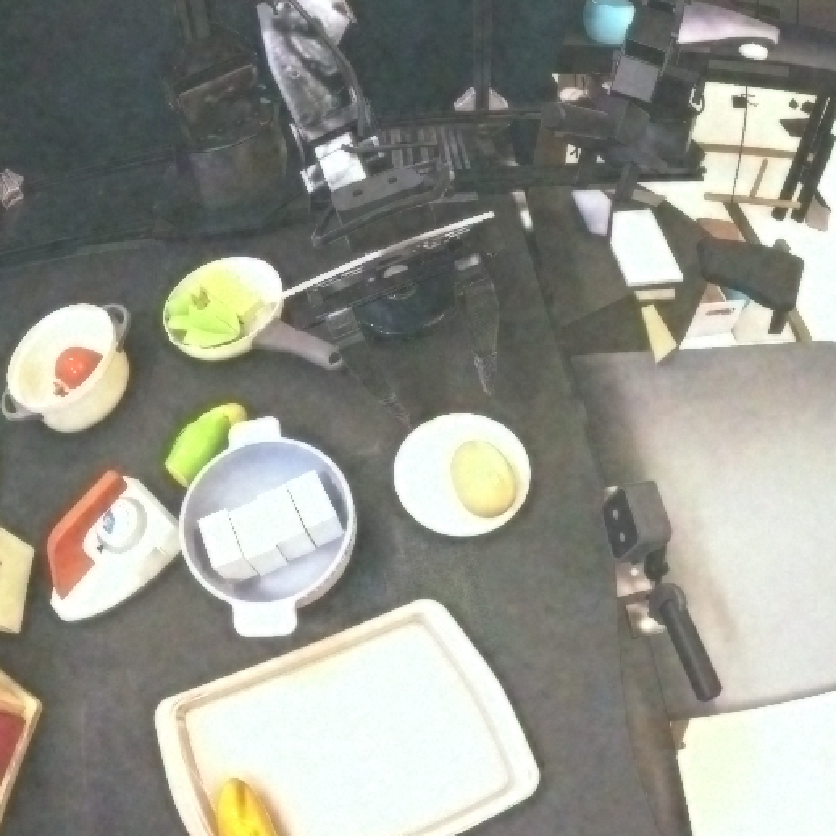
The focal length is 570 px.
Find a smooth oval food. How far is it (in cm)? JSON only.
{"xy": [486, 480], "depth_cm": 36.4}
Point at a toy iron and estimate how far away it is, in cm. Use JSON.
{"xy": [105, 538], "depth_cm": 33.8}
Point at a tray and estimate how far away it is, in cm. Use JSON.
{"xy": [384, 748], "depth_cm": 28.8}
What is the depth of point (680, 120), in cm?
59.5
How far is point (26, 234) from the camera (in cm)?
62.6
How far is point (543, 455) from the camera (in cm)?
42.5
